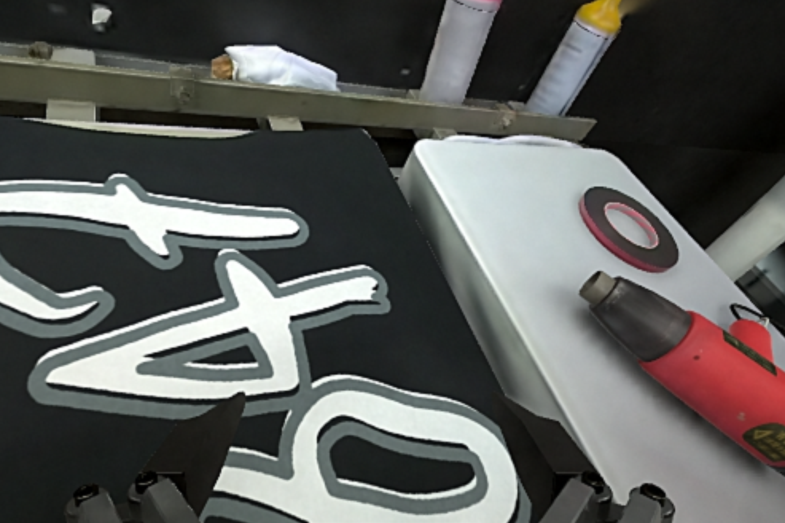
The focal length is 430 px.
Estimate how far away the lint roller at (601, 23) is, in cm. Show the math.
Actual span: about 6.7 cm
Opposite edges: (578, 11), (618, 33)
Apparent span = sqrt((618 - 578)^2 + (33 - 11)^2) = 46 px
Depth = focal length * actual span / apparent span = 430 * 6.7 / 46 = 62.6 cm
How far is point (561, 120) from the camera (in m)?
0.72
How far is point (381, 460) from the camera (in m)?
0.29
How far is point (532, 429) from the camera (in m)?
0.14
